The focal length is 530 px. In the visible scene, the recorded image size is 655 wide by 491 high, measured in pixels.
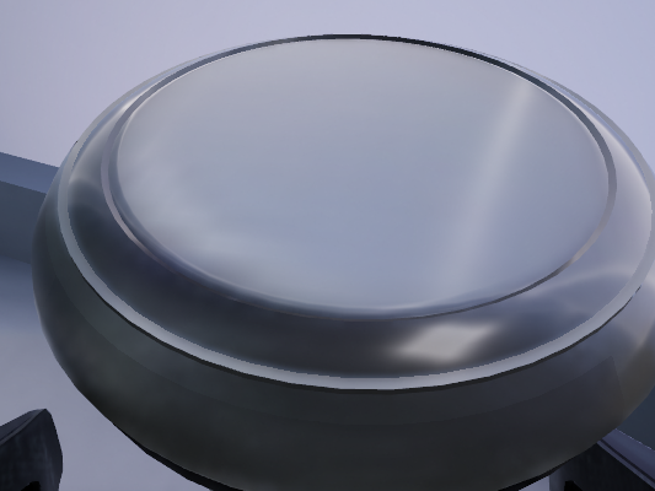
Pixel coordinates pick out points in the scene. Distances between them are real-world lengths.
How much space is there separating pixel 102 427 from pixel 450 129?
23.5 centimetres

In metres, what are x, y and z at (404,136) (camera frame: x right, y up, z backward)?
(0.007, 0.010, -0.049)

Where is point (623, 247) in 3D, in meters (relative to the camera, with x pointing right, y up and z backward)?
(0.022, 0.000, -0.040)

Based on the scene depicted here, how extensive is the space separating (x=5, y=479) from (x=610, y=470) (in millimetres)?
88

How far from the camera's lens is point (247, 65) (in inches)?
2.39

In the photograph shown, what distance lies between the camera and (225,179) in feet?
0.15

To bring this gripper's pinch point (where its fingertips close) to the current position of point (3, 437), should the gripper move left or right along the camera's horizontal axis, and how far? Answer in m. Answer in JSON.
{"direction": "left", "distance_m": 0.045}

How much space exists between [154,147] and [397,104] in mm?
24

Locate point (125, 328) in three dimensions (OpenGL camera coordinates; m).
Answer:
(-0.014, -0.006, -0.036)

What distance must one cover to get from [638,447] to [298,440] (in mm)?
69

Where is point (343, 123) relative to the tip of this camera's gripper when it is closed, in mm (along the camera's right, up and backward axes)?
(6, 47, 44)

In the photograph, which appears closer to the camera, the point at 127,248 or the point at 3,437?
the point at 127,248

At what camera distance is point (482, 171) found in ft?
0.15

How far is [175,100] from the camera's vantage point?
0.06 meters

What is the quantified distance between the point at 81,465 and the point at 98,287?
0.734 feet

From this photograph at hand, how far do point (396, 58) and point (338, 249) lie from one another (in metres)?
0.03

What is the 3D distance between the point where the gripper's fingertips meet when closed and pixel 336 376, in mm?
68

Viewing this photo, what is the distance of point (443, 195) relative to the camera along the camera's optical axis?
0.04 m

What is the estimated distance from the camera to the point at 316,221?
4.1cm

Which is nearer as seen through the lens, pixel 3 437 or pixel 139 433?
pixel 139 433

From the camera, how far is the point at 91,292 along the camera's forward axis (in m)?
0.04

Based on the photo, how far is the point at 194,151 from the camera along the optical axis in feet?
0.16

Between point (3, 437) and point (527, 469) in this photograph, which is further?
point (3, 437)

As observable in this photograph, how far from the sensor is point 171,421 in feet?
0.11

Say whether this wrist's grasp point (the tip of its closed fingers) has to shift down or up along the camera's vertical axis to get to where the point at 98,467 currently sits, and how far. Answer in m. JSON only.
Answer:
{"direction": "down", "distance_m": 0.059}
